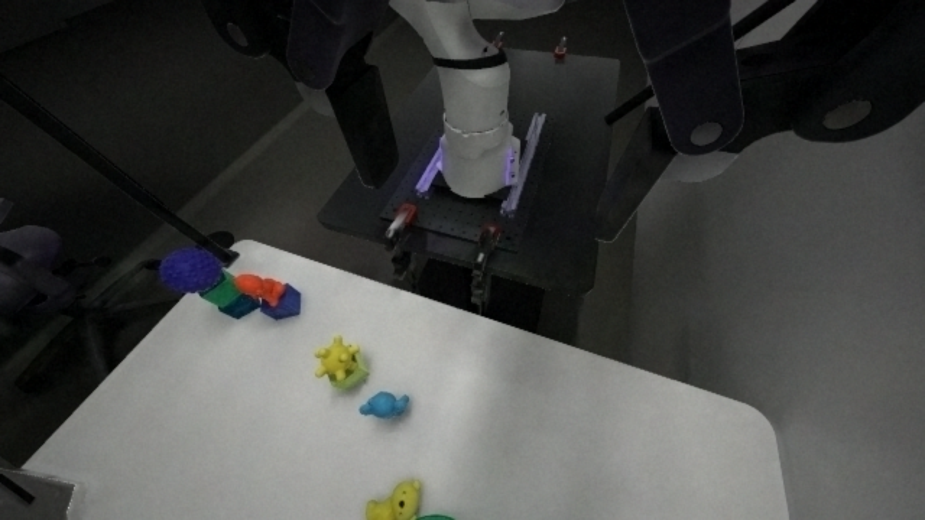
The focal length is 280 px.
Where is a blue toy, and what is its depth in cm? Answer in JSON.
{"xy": [385, 403], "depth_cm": 44.7}
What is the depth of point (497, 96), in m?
0.437
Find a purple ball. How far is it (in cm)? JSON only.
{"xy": [191, 265], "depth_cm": 49.3}
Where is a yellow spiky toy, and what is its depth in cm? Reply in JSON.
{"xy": [331, 360], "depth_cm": 46.2}
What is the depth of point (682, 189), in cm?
106.3
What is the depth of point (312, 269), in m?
0.687
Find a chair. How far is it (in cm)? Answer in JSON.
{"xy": [35, 247], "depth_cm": 99.7}
